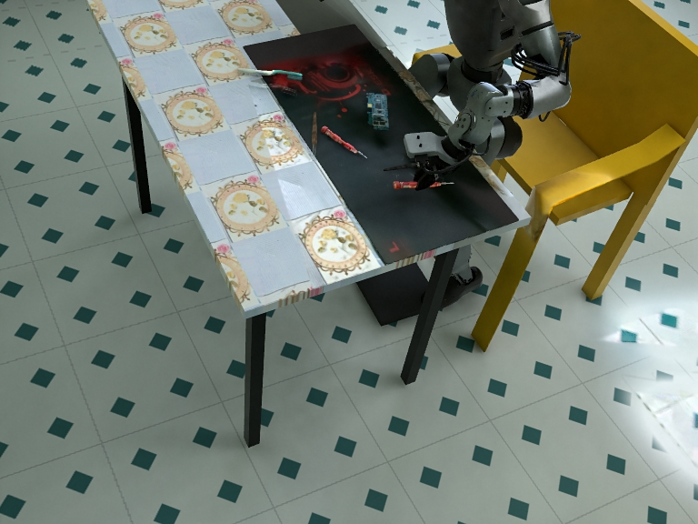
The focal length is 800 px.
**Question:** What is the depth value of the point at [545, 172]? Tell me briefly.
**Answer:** Depth: 2.10 m.

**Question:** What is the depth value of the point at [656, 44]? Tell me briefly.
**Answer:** Depth: 1.87 m.

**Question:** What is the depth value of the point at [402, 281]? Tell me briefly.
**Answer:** Depth: 2.32 m.

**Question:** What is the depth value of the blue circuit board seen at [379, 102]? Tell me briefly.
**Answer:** Depth: 1.76 m.

